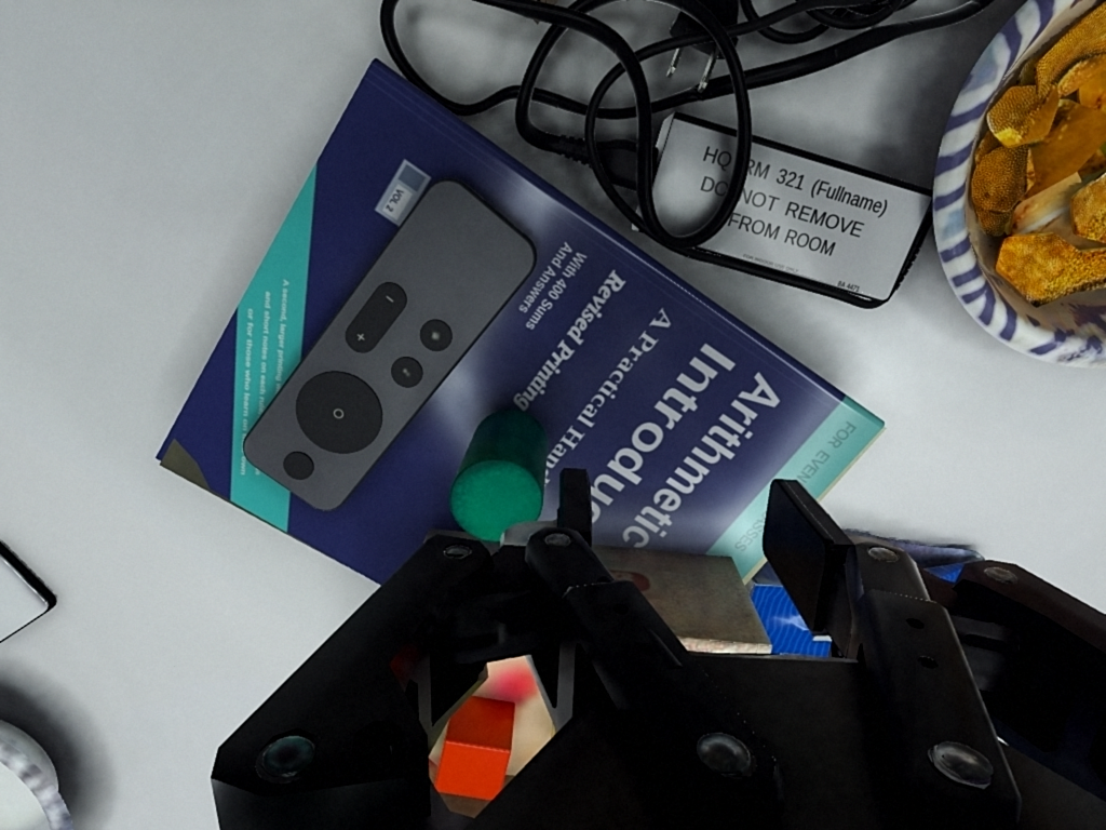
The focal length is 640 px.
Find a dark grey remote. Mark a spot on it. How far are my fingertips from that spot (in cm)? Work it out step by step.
Where the fingertips would meet: pixel (673, 503), depth: about 17.0 cm
Dark grey remote: pixel (468, 241), depth: about 22.8 cm
Ahead = object depth - fingertip depth = 22.8 - 17.0 = 5.8 cm
Right of the fingertips: about -6.2 cm
Down from the fingertips: about -8.5 cm
Distance = sqrt(ahead^2 + right^2 + down^2) = sqrt(5.8^2 + (-6.2)^2 + (-8.5)^2) = 12.0 cm
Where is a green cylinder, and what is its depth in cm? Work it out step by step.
Position in the image: (509, 497)
Edge pixels: (463, 458), (544, 493)
Size in the image = sqrt((544 - 463)^2 + (493 - 458)^2) = 88 px
Actual size: about 3.0 cm
Depth = focal length * actual size / size in the image = 640 * 3.0 / 88 = 21.8 cm
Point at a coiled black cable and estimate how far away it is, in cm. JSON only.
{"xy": [871, 11], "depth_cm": 24.3}
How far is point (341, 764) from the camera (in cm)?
7.1
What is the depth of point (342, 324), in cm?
23.8
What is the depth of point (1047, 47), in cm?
24.2
